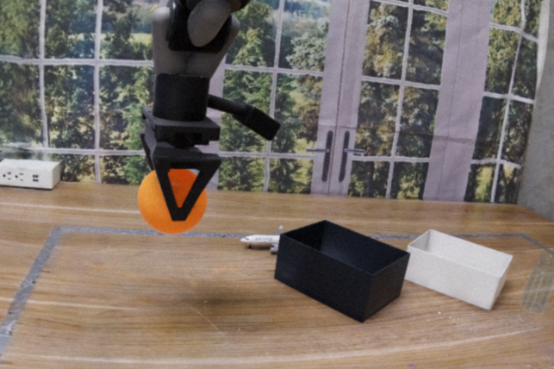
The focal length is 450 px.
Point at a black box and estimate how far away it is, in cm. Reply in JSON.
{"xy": [339, 279], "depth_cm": 59.5}
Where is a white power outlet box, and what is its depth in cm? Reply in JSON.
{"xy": [41, 171], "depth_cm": 86.3}
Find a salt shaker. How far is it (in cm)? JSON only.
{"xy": [547, 264], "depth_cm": 62.9}
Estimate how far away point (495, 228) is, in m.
1.05
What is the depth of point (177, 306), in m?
0.56
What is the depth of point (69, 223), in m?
0.74
